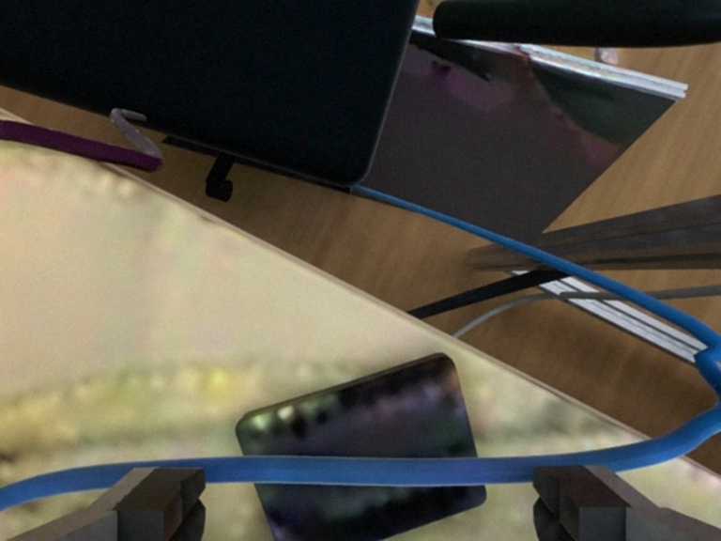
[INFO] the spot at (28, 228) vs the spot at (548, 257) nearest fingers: the spot at (28, 228)
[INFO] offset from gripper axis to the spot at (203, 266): left by 5 cm, up by 5 cm
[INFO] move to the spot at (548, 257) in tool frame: right by 10 cm, up by 6 cm, forward by 11 cm
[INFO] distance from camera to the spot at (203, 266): 11 cm
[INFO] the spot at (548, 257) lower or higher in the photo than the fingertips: higher
